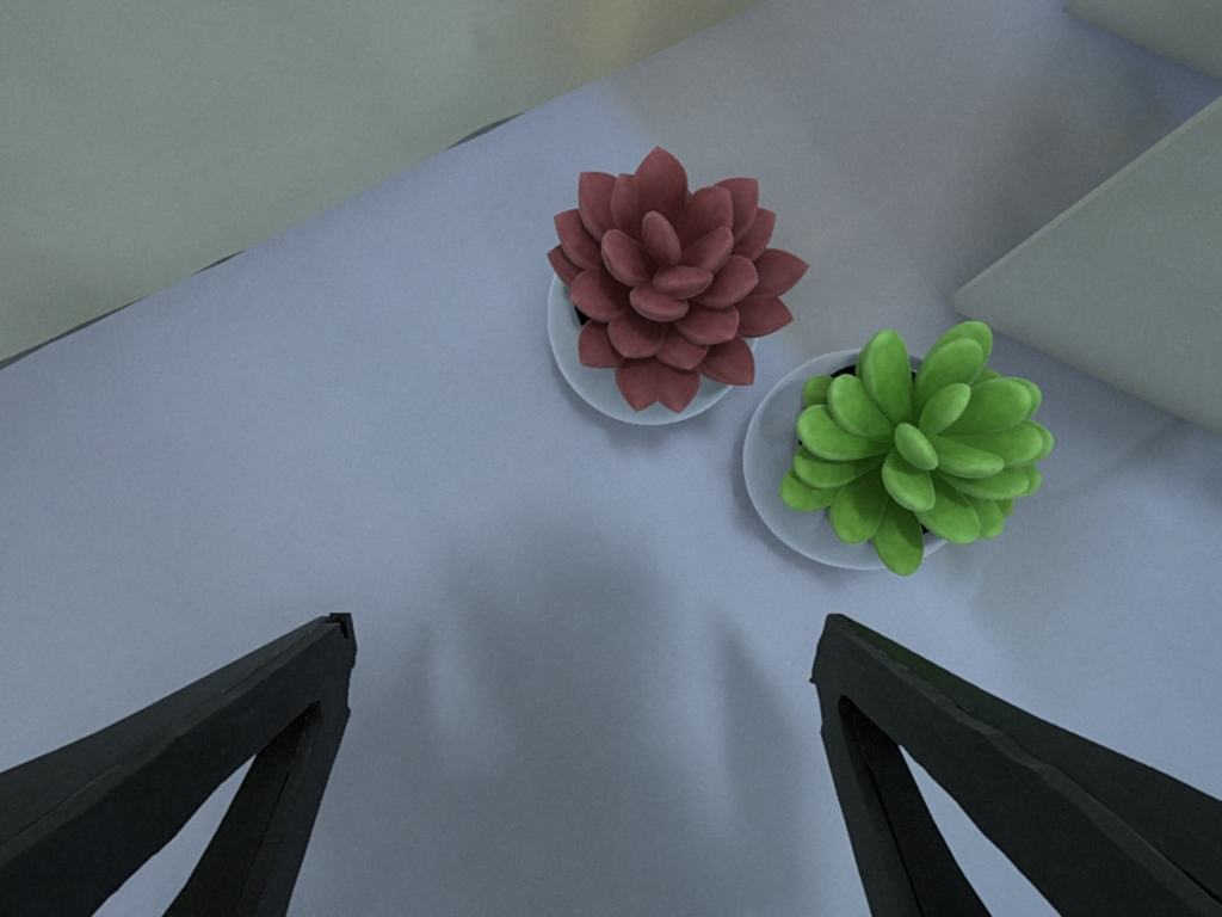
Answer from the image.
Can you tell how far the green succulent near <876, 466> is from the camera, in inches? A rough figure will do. 5 in.
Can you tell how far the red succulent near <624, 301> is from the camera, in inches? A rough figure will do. 5 in.
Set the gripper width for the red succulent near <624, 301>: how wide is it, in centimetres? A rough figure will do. 6 cm.
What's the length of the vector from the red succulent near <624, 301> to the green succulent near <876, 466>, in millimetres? 77 mm.
